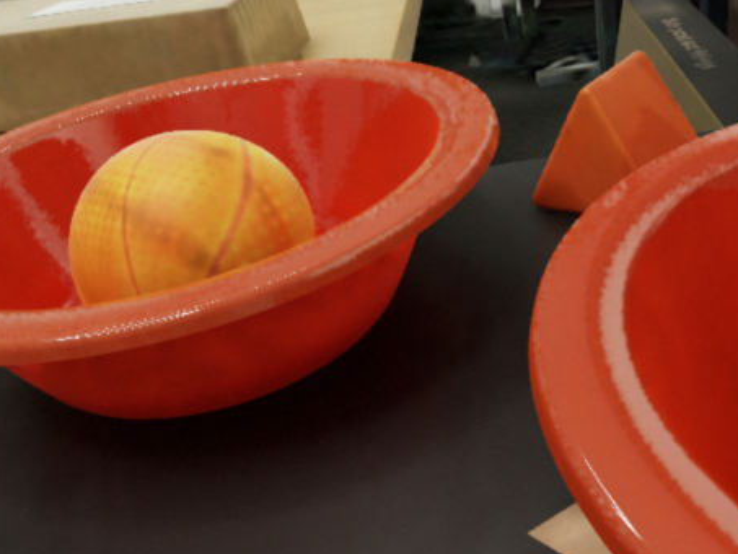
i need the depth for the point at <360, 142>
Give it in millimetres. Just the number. 279
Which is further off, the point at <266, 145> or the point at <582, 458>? point at <266, 145>
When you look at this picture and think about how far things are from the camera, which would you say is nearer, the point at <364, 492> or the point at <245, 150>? point at <364, 492>
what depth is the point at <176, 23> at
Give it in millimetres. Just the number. 341
